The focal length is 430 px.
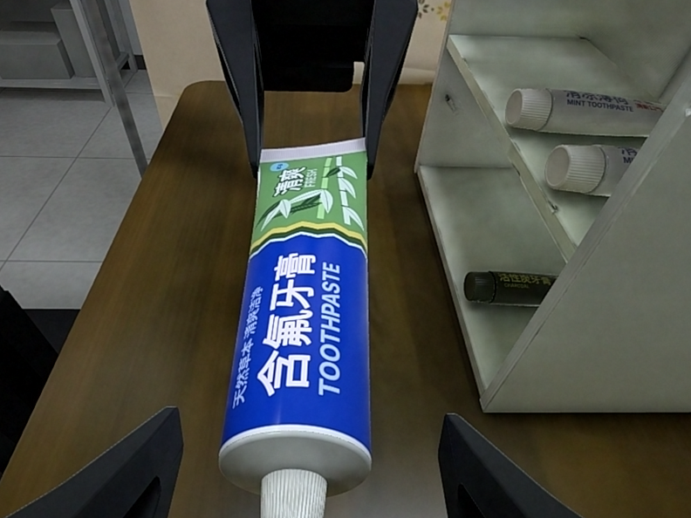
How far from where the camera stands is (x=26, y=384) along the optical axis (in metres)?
0.654

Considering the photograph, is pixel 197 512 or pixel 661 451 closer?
pixel 197 512

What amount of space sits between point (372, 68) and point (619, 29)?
38.6 cm

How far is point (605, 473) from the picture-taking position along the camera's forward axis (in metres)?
0.316

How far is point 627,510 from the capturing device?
300 millimetres

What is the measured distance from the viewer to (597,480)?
0.312m

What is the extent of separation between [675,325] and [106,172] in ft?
6.247

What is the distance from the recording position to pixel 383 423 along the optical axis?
327 millimetres

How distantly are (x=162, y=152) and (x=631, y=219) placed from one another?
1.728ft

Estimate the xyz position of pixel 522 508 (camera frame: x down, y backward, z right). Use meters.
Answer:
(0.038, -0.067, 0.027)

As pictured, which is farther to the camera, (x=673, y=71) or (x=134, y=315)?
(x=673, y=71)

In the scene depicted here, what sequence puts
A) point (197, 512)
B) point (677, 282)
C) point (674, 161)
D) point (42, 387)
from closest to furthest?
point (674, 161) → point (677, 282) → point (197, 512) → point (42, 387)

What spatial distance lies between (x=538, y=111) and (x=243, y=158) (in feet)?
1.235

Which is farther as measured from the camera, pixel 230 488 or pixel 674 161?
pixel 230 488

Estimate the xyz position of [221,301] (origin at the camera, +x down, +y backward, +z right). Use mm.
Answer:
(39, -394, -117)

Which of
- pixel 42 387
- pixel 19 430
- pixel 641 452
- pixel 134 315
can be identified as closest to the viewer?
pixel 641 452

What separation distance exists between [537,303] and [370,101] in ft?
0.885

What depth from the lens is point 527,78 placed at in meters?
0.369

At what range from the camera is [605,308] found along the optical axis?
0.245 meters

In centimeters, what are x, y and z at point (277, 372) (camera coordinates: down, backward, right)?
(2.6, -9.7, -1.6)

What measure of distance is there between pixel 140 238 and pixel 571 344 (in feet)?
1.315

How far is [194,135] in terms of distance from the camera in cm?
58.4

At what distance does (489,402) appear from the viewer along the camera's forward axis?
0.327 meters
